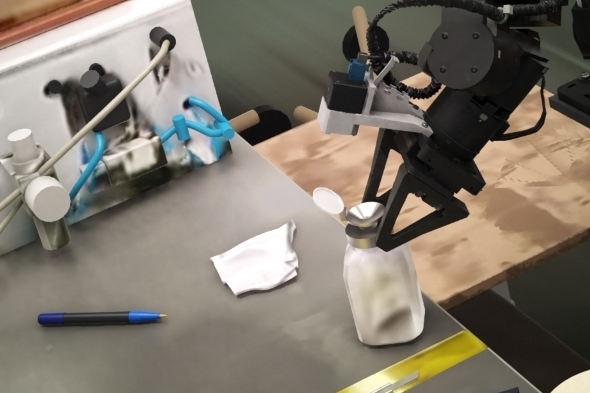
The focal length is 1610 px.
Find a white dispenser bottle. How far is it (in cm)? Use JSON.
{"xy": [391, 315], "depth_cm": 138.9}
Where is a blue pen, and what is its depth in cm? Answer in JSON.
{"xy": [72, 318], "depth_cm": 154.7}
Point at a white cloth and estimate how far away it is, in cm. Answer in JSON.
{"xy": [247, 266], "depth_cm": 156.1}
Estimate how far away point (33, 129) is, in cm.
167.4
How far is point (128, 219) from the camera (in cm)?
171.5
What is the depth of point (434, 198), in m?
1.315
